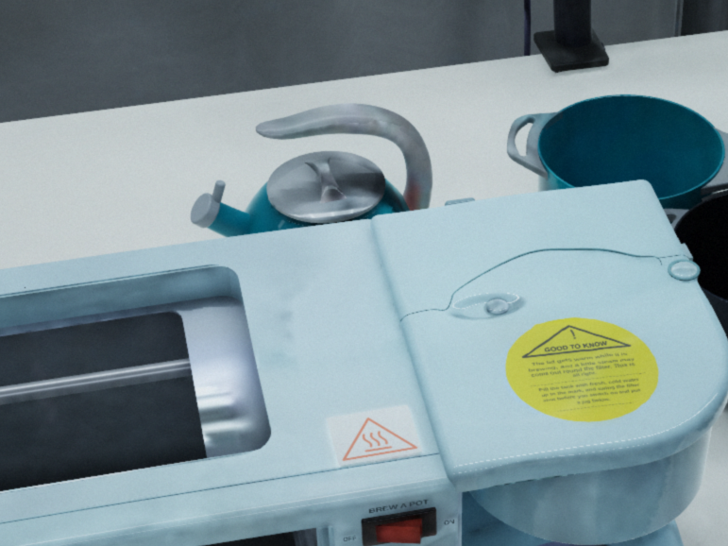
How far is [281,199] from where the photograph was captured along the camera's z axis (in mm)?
1164

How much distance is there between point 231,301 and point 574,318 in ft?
0.535

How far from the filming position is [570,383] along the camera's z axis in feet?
2.744

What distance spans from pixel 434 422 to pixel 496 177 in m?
0.507

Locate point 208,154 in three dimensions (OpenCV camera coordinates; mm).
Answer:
(-106, -80, 1341)

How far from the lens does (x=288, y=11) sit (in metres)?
1.935

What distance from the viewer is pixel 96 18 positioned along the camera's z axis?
1.864 metres

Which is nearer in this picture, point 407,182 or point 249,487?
point 249,487

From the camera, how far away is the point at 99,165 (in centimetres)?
133.5

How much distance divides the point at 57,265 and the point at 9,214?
390mm

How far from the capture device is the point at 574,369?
843 mm

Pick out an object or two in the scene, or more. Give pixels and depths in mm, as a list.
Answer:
- kettle [338, 188]: 1162 mm

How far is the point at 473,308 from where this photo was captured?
0.878 m

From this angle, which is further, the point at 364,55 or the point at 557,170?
the point at 364,55

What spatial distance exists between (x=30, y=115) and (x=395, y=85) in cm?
63.3

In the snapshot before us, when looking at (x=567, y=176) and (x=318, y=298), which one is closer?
(x=318, y=298)

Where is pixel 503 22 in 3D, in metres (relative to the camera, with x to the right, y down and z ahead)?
(0.137, -0.246, 1.935)

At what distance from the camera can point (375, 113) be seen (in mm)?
1148
